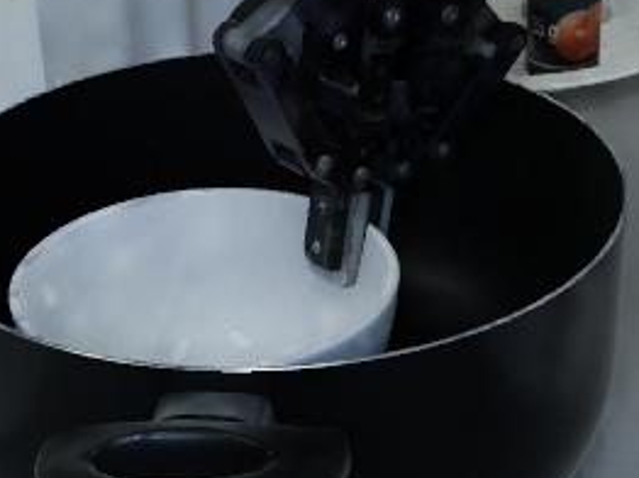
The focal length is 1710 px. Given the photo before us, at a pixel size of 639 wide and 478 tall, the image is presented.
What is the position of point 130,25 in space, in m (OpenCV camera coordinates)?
(-0.081, -0.091, 0.731)

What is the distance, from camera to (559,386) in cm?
52.9

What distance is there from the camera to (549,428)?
533 millimetres

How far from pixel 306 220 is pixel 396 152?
4.8 centimetres

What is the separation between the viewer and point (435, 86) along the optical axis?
0.59 m

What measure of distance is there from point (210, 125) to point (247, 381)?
240 millimetres

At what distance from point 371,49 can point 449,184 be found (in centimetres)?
14.1

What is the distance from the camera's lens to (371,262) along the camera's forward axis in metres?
0.60

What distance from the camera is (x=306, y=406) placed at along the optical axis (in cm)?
48.4

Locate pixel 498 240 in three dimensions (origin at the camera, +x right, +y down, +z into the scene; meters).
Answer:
(0.072, 0.001, 0.687)

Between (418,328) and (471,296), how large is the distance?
2.5 centimetres

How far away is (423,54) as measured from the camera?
0.58 meters

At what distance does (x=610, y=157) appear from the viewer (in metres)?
0.60

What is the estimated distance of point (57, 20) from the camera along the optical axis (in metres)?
0.73

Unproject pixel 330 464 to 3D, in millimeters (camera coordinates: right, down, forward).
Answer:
(3, 58, 436)

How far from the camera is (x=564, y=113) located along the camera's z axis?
0.63 meters
